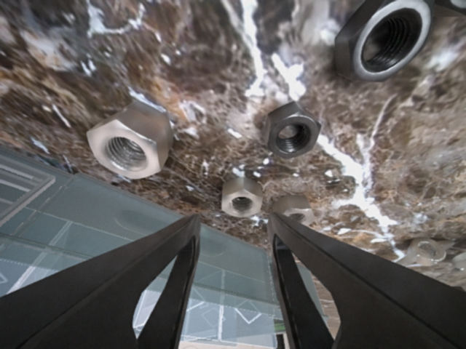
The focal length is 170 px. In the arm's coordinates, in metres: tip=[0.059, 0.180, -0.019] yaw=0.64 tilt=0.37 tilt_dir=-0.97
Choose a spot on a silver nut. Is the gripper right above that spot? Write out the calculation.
Silver nut: at (250, 185)
Spot straight below the gripper: (234, 192)
Gap right in the image ≈ 0.010 m
Gap up in the image ≈ 0.013 m
Image right, in the arm's axes = (cos(yaw), sin(yaw)) = (cos(0.64), sin(0.64)) = (0.802, 0.597)
Image up, in the arm's axes = (-sin(yaw), cos(yaw)) = (-0.597, 0.802)
Move = gap right × image right + gap up × image up = 0.010 × (0.802, 0.597) + 0.013 × (-0.597, 0.802) = (0.000, 0.016) m
Goal = tip + move = (0.059, 0.180) + (0.000, 0.016) = (0.059, 0.196) m
Length of the move = √(0.000² + 0.016²) = 0.016 m
Lined up (within 0.02 m)? 0.016 < 0.02, so yes
